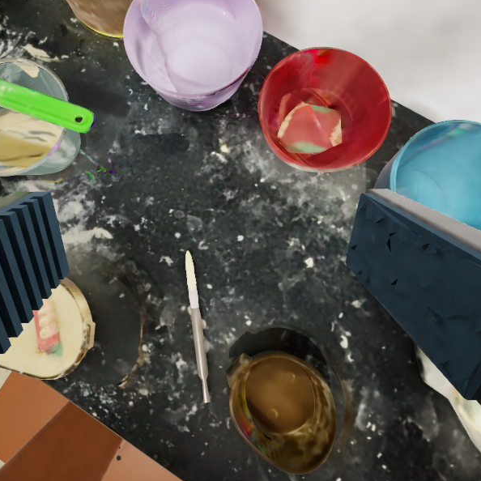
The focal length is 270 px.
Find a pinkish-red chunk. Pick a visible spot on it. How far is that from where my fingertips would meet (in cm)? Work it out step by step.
Where the fingertips would meet: pixel (207, 232), depth ≈ 7.5 cm
Pinkish-red chunk: pixel (321, 134), depth ≈ 23.8 cm
Ahead = object depth - fingertip depth = 23.8 - 7.5 = 16.3 cm
Right of the fingertips ≈ 9.4 cm
Down from the fingertips ≈ -7.6 cm
Total distance = √(ahead² + right² + down²) = √(16.3² + 9.4² + (-7.6)²) = 20.3 cm
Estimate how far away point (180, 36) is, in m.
0.265
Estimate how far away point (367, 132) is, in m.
0.252
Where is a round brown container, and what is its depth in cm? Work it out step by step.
Location: (291, 410)
Edge pixels: (231, 417), (335, 407)
Size in the image = √((335 - 231)² + (417 - 407)²) = 104 px
Physical size ≈ 8.3 cm
Distance from the camera = focal length × physical size / size in the image = 270 × 8.3 / 104 = 21.5 cm
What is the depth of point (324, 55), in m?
0.244
